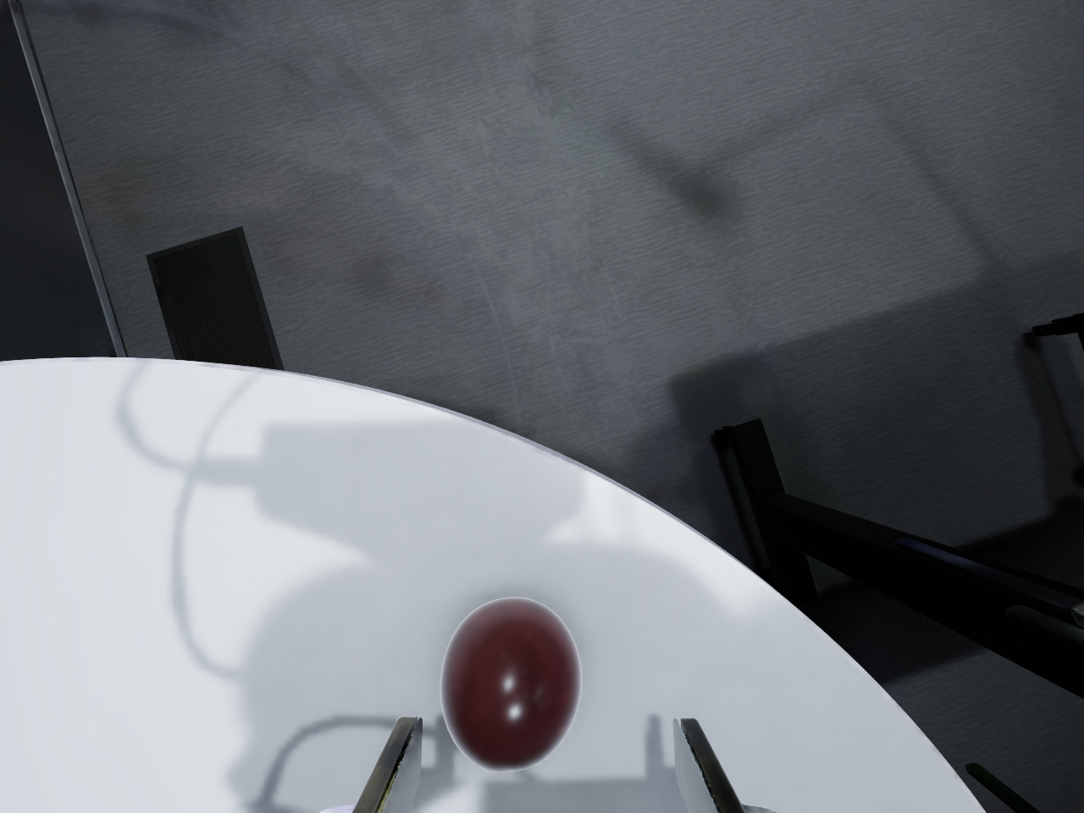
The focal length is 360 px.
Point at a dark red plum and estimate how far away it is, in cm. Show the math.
Position in the image: (495, 699)
Edges: (440, 684), (581, 684)
Size in pixels = 581 - 440 = 141 px
Actual size ≈ 5.1 cm
Depth = focal length · actual size / size in pixels = 360 · 5.1 / 141 = 13.0 cm
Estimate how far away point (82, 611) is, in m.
0.16
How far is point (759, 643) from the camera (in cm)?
16.9
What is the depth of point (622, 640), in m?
0.17
